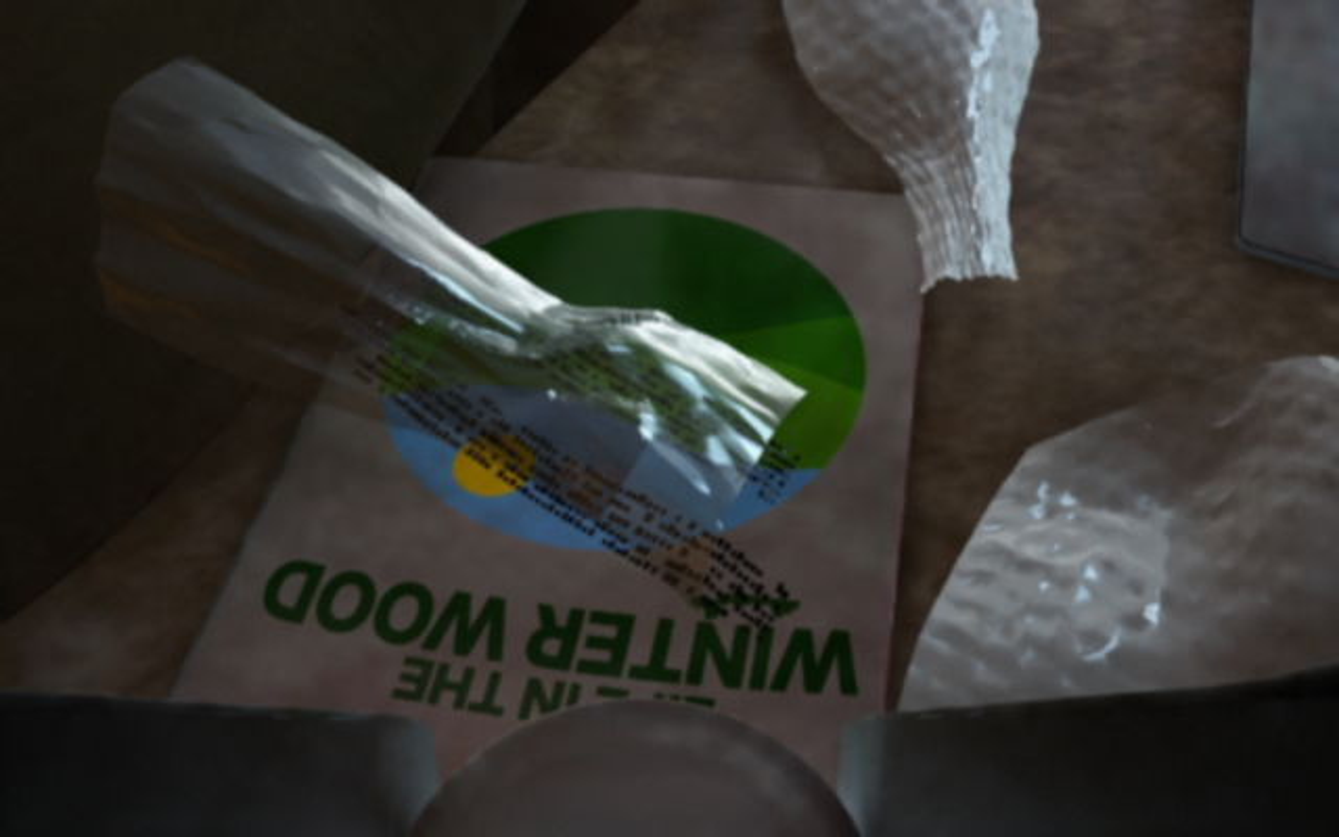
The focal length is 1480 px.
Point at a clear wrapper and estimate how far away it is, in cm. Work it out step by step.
Location: (308, 289)
Edges: (102, 161), (745, 485)
Apparent size = sqrt((745 - 102)^2 + (485 - 161)^2) = 720 px
Physical size ≈ 15.8 cm
Depth = focal length * physical size / apparent size = 1480 * 15.8 / 720 = 32.5 cm
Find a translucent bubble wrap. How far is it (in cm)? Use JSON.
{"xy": [944, 80], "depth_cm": 42.8}
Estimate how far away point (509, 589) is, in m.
0.342
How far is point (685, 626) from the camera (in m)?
0.333
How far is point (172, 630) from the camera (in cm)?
34.1
